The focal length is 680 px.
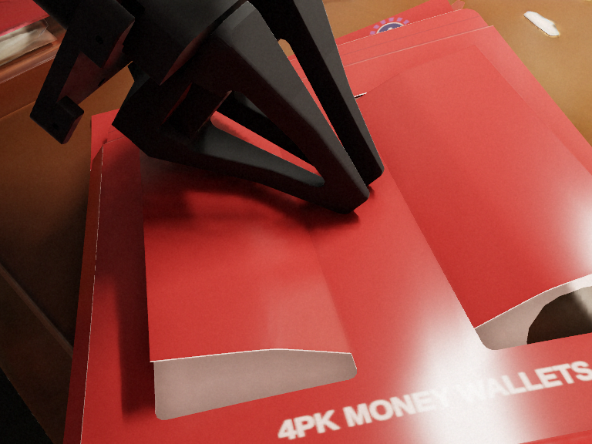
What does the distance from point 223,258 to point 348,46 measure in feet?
0.511

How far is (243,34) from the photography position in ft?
0.645

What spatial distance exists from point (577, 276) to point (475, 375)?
4.2 cm

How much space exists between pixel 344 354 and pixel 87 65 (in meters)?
0.119

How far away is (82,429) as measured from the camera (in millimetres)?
182

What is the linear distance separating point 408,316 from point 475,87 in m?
0.111

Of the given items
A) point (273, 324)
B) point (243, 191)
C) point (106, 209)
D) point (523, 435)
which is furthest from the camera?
point (106, 209)

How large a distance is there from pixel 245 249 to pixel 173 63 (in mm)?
64

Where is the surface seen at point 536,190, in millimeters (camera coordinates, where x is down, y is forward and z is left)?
(-10, 223, -79)

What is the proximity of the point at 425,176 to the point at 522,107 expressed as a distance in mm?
46

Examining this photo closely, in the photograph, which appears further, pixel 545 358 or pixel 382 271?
pixel 382 271

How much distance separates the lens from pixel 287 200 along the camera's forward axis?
249 mm

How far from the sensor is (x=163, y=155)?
0.780 ft

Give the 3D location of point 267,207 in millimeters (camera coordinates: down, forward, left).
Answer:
(-5, 241, 10)

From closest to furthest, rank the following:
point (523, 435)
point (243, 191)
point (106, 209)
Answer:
point (523, 435) → point (243, 191) → point (106, 209)

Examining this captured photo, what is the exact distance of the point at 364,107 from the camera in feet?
0.946

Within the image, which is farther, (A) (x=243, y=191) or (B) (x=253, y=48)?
(A) (x=243, y=191)

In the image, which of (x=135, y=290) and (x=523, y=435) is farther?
(x=135, y=290)

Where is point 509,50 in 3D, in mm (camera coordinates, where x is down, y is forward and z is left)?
(-77, 305, -95)

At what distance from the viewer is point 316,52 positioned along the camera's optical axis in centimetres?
22.5

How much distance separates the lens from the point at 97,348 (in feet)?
0.680

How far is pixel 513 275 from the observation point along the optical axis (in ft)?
0.666

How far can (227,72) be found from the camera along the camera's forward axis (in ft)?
0.658
